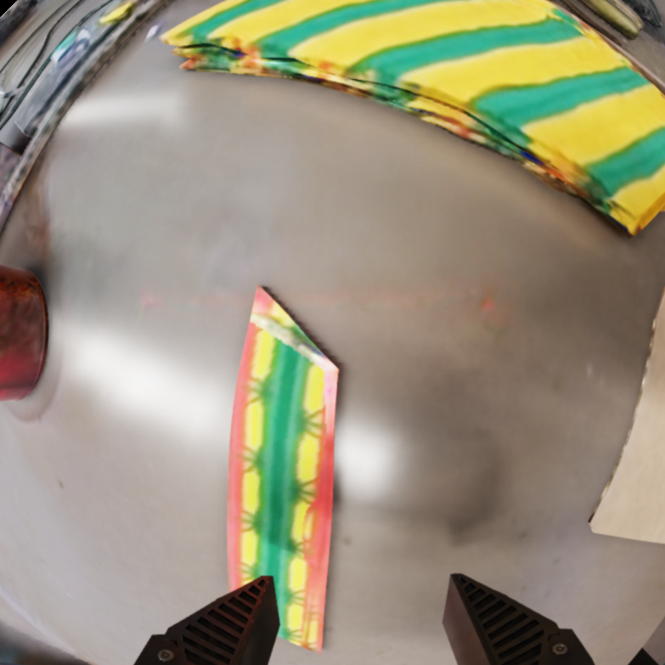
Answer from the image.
**Distance of the patterned strip at pixel x=284, y=358 from the lens? Use centimeters. Return JSON.**
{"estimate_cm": 14.5}

**Tell me how far into the scene pixel x=163, y=100 sits, measured from the camera. Use centimeters. Return JSON.**
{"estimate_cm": 16.8}

**Which is at a greater distance from the camera, pixel x=50, y=529 or pixel x=528, y=72? Return JSON.**
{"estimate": "pixel x=50, y=529"}

**the depth at pixel x=191, y=586? Use centimeters. Return JSON.**
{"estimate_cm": 14.7}

